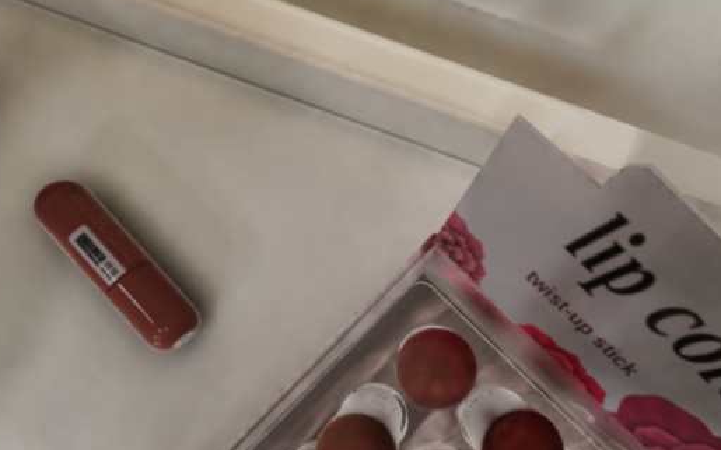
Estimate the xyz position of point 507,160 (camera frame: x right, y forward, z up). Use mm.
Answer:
(28, 104, 12)

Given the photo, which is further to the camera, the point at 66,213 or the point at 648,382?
the point at 66,213

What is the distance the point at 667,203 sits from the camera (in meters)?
0.085

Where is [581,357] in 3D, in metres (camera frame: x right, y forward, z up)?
(0.049, 0.120, -0.029)

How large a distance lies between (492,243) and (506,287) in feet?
0.039

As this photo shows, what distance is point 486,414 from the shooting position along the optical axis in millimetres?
155

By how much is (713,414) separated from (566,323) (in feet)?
0.106

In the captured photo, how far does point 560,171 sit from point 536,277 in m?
0.028

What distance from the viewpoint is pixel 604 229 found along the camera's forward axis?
9.7 centimetres

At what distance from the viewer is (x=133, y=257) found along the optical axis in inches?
8.67

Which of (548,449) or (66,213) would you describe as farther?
(66,213)

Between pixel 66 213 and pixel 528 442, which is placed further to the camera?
pixel 66 213

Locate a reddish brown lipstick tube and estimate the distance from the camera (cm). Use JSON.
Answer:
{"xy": [168, 317], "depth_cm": 21.2}

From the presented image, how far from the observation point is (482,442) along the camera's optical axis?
14.2cm

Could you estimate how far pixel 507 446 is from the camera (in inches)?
5.31

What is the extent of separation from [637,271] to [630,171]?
20mm

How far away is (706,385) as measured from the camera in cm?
9.9

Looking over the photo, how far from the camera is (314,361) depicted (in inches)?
5.86
